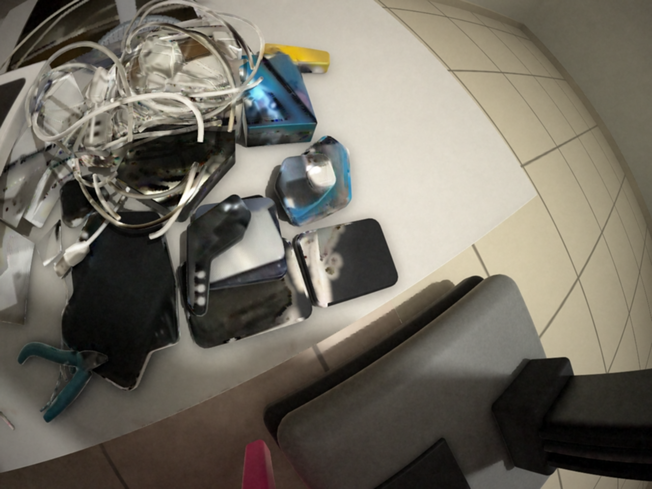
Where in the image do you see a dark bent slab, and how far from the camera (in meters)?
[214,231], 0.193 meters

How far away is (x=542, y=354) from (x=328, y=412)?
1.320ft

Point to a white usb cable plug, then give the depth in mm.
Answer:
(64, 265), 163 mm

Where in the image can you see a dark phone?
(365, 268)

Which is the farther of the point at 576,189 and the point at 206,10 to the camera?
the point at 576,189

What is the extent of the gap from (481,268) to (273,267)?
62.0cm

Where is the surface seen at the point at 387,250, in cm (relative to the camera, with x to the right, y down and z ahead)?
(5.2, 0.5, 24.4)

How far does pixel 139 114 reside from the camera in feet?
0.633

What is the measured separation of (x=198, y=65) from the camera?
0.714 ft

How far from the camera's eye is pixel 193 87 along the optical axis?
0.673 ft

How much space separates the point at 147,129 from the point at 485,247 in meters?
0.745

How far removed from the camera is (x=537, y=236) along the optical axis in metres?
0.766

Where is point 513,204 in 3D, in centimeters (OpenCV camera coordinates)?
(24.5, -5.3, 32.8)

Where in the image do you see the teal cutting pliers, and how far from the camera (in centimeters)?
(84, 375), 14.5 centimeters

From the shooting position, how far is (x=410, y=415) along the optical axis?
1.052 feet

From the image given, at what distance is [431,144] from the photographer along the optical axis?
31.6cm

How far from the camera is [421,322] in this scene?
466 millimetres

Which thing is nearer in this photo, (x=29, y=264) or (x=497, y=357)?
(x=29, y=264)

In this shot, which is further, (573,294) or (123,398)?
(573,294)

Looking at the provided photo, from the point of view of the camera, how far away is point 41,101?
12.3cm

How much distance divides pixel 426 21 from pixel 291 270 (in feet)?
4.846
